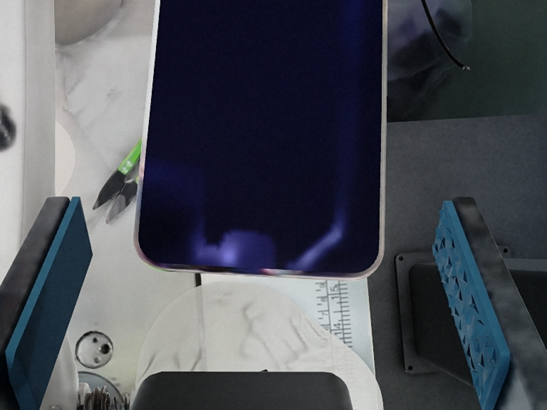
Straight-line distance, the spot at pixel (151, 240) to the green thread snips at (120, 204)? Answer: ~0.268 meters
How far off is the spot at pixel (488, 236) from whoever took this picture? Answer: ~0.154 meters
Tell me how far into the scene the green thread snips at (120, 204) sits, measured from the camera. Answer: ~0.453 meters
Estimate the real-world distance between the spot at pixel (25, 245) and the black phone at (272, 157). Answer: ~0.079 meters
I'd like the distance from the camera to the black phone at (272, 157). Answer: ~0.199 meters
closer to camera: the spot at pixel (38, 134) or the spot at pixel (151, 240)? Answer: the spot at pixel (151, 240)
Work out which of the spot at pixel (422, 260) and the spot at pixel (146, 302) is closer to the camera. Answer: the spot at pixel (146, 302)
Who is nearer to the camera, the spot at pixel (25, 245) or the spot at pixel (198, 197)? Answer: the spot at pixel (25, 245)
